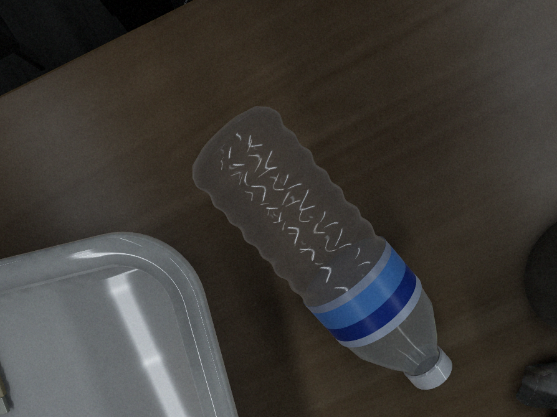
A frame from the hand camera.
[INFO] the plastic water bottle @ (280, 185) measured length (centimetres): 18.0
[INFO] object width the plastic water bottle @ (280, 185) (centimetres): 5.5
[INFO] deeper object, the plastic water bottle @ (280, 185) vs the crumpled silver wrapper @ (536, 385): crumpled silver wrapper
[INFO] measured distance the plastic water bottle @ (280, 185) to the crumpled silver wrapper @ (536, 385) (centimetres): 23.7
